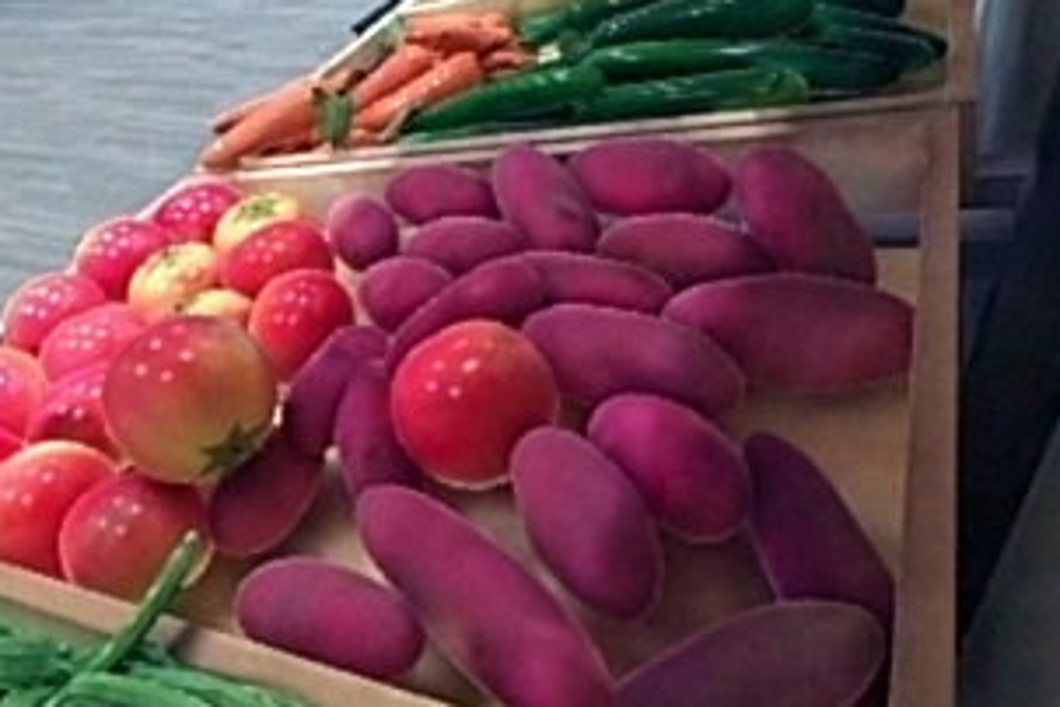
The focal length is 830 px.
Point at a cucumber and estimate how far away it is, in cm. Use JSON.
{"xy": [634, 64], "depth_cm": 64.2}
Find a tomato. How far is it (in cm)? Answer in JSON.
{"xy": [449, 397], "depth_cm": 35.9}
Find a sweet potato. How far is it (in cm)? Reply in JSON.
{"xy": [655, 432], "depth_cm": 32.9}
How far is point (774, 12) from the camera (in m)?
0.66
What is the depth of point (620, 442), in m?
0.34
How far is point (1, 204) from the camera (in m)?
2.28
